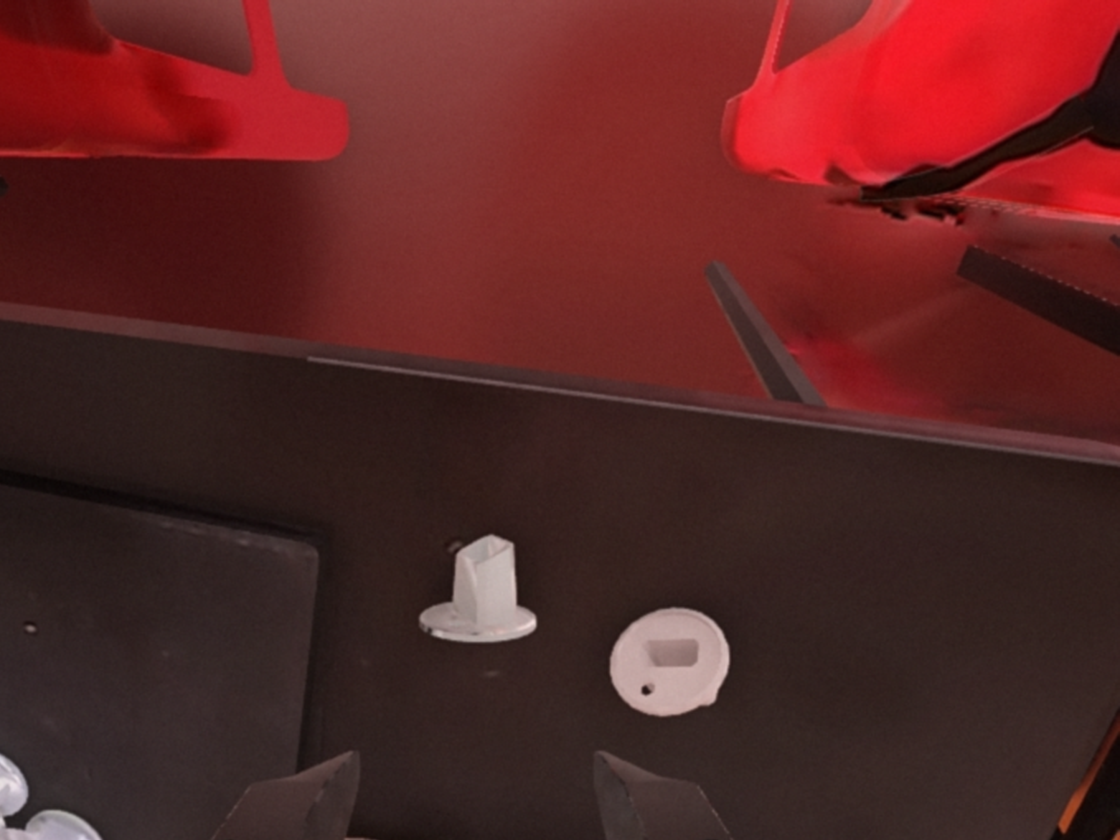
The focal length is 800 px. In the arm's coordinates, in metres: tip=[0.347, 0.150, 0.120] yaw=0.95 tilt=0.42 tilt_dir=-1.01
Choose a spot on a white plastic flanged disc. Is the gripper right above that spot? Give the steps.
White plastic flanged disc: pixel (668, 639)
Spot straight below the gripper: (526, 567)
Offset right in the image ~ 0.043 m
Offset up in the image ~ -0.014 m
Image right, in the arm's axes = (cos(yaw), sin(yaw)) = (cos(0.95), sin(0.95)) = (0.582, 0.813)
Image up, in the arm's axes = (-sin(yaw), cos(yaw)) = (-0.813, 0.582)
Move = offset right * image right + offset up * image up = 0.043 * (0.582, 0.813) + (-0.014) * (-0.813, 0.582) = (0.036, 0.027) m
Target = tip + move = (0.347, 0.150) + (0.036, 0.027) = (0.383, 0.177) m
Length of the move = sqrt(0.036**2 + 0.027**2) = 0.045 m
Lined up (within 0.02 m)? 0.045 >= 0.02, so no
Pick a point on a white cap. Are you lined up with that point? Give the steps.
White cap: pixel (489, 566)
Spot straight below the gripper: (526, 567)
Offset right in the image ~ -0.008 m
Offset up in the image ~ 0.010 m
Image right, in the arm's axes = (cos(yaw), sin(yaw)) = (cos(0.95), sin(0.95)) = (0.582, 0.813)
Image up, in the arm's axes = (-sin(yaw), cos(yaw)) = (-0.813, 0.582)
Move = offset right * image right + offset up * image up = -0.008 * (0.582, 0.813) + 0.010 * (-0.813, 0.582) = (-0.013, -0.001) m
Target = tip + move = (0.347, 0.150) + (-0.013, -0.001) = (0.334, 0.149) m
Length of the move = sqrt((-0.013)**2 + (-0.001)**2) = 0.013 m
Lined up (within 0.02 m)? 0.013 < 0.02, so yes
